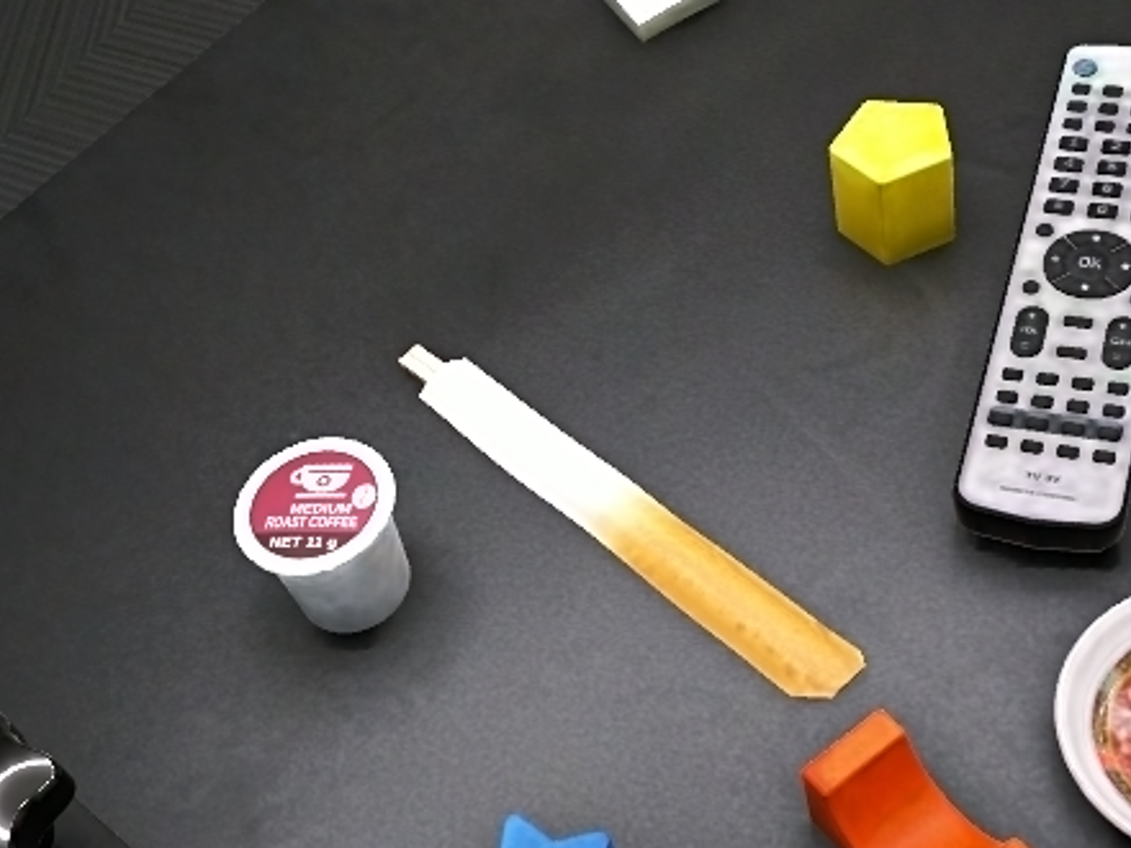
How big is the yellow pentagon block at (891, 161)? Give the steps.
Actual span ≈ 5.3 cm
Edges: (889, 103), (895, 261)
Apparent span = sqrt((895 - 889)^2 + (261 - 103)^2) = 158 px
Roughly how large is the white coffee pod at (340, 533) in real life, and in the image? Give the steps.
Actual span ≈ 6.0 cm
Edges: (267, 460), (403, 595)
Apparent span = sqrt((403 - 267)^2 + (595 - 460)^2) = 192 px
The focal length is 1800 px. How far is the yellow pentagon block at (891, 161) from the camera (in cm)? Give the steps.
Distance from the camera = focal length * actual span / apparent span = 1800 * 5.3 / 158 = 60.4 cm
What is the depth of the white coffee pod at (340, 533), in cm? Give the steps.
Distance from the camera = focal length * actual span / apparent span = 1800 * 6.0 / 192 = 56.2 cm
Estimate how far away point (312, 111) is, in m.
0.733
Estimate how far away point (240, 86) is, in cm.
75.3
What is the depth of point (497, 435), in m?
0.603
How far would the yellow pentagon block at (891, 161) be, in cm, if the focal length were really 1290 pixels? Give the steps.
Distance from the camera = focal length * actual span / apparent span = 1290 * 5.3 / 158 = 43.3 cm
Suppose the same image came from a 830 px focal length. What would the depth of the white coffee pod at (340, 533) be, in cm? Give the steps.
Distance from the camera = focal length * actual span / apparent span = 830 * 6.0 / 192 = 25.9 cm
